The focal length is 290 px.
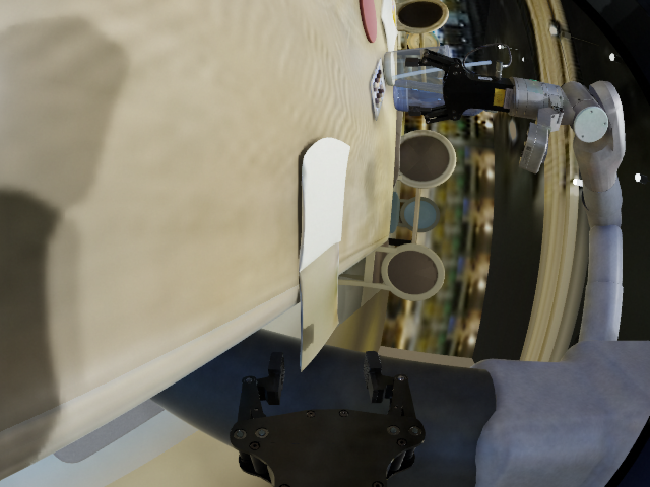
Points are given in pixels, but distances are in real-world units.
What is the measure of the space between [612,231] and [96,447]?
1.16m

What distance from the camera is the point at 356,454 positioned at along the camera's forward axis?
9.8cm

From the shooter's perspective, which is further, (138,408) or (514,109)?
(138,408)

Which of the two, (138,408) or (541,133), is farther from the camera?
(138,408)

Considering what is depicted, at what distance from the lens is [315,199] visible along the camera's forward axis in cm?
17.6

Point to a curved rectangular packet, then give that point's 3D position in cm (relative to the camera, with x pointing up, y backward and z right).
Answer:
(321, 304), at (-4.7, -21.5, -0.3)

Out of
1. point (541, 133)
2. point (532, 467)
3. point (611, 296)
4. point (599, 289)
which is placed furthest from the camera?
point (599, 289)

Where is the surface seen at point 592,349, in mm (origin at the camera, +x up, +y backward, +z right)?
(-140, -239, 352)

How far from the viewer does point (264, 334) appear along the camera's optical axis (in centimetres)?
32.8

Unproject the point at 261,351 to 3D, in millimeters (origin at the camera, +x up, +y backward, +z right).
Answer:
(-118, -291, -69)

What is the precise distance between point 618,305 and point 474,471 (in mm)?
461

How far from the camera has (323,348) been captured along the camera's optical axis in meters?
0.31

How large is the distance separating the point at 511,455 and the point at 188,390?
0.33 m

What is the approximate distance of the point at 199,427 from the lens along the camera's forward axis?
0.891 feet

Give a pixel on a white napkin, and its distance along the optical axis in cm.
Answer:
[385, 16], 37.6 cm

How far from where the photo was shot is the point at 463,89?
311mm

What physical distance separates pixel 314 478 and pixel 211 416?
0.23 meters

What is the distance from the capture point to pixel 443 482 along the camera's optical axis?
17.5cm

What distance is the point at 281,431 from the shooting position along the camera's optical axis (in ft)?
0.36
